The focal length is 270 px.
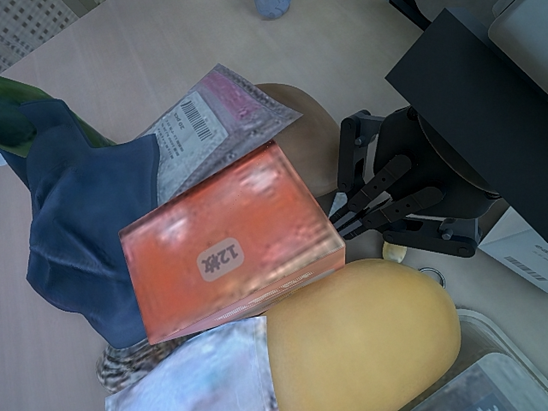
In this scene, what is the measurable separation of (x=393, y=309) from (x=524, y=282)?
0.143 meters

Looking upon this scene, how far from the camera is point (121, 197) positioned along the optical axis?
0.221m

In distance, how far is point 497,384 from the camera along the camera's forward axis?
17.0 centimetres

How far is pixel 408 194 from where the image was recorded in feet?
0.592

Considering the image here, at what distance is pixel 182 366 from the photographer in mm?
173

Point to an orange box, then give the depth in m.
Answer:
(191, 256), 0.127 m

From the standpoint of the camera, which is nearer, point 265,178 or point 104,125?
point 265,178

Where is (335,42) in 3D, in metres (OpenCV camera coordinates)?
(0.079, -0.211, 0.348)

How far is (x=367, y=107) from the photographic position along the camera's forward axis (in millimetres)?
310

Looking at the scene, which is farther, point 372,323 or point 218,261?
point 372,323

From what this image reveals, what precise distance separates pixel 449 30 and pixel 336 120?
0.238 metres

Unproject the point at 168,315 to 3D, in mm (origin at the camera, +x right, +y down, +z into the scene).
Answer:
(-48, 50, 122)

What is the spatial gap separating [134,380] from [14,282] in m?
0.249

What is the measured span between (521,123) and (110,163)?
264 millimetres

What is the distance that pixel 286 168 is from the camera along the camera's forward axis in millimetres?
129

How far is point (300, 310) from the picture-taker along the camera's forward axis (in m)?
0.194

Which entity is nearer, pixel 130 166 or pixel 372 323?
pixel 372 323

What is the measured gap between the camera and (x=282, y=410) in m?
0.171
